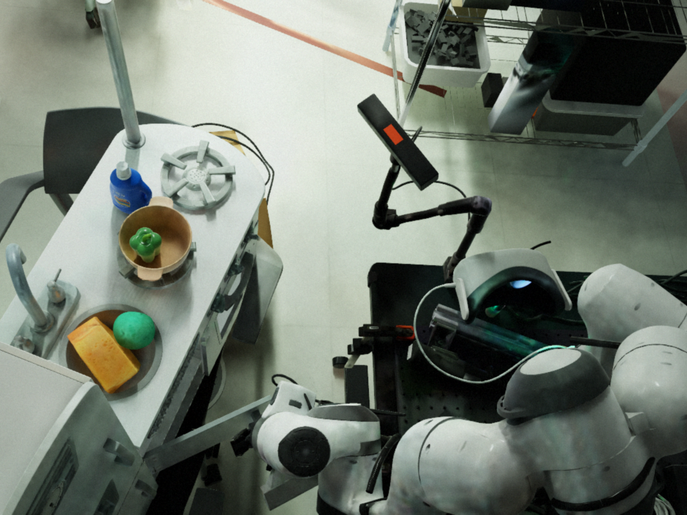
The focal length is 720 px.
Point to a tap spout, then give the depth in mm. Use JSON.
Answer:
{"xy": [15, 271], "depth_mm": 1047}

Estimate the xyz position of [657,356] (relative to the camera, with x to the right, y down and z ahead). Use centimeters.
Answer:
(36.0, 11.3, 83.2)

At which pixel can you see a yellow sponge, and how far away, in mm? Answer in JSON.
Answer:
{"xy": [102, 362], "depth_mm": 1128}

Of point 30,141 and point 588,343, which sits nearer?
point 588,343

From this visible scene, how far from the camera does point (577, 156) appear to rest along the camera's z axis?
105.26 inches

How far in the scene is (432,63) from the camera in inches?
98.85

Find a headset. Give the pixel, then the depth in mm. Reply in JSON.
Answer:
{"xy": [510, 279], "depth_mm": 1314}

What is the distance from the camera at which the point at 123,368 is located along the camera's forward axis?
44.73 inches

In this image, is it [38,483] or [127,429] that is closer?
[38,483]

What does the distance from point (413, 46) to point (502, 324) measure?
1380 mm

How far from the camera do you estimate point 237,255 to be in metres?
1.355

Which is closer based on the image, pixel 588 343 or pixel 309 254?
pixel 588 343

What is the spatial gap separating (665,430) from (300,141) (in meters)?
1.903

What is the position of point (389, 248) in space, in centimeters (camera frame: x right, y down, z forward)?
(15.2, -3.1, 237.5)

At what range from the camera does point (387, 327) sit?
137.3 cm

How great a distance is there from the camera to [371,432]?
3.490ft

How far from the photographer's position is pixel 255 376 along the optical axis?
2.109 metres

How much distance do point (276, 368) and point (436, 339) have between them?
2.738ft

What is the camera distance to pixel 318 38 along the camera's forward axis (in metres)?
2.746

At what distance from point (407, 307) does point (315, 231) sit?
955 mm
